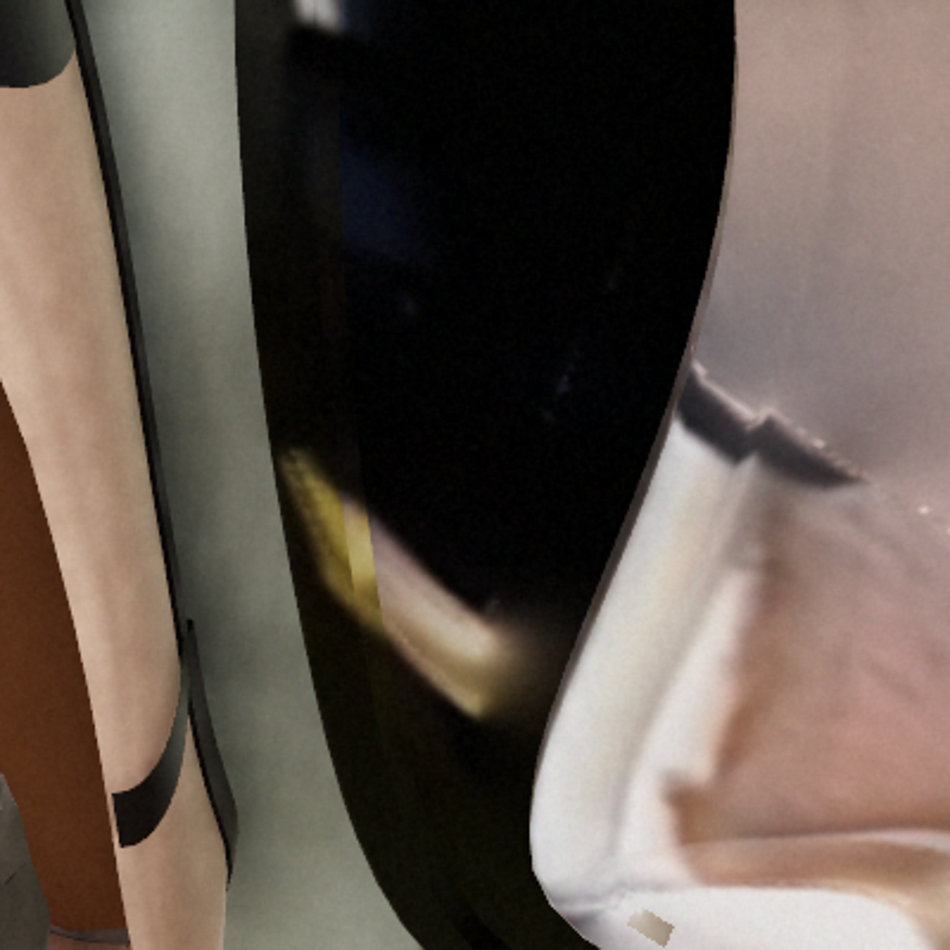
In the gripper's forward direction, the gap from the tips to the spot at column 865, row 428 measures 0.074m.
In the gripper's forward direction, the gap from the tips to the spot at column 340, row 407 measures 0.084m.
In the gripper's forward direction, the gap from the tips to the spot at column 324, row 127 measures 0.077m.
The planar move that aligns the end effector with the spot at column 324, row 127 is 0.029m to the left and 0.024m up.
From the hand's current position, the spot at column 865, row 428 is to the right.
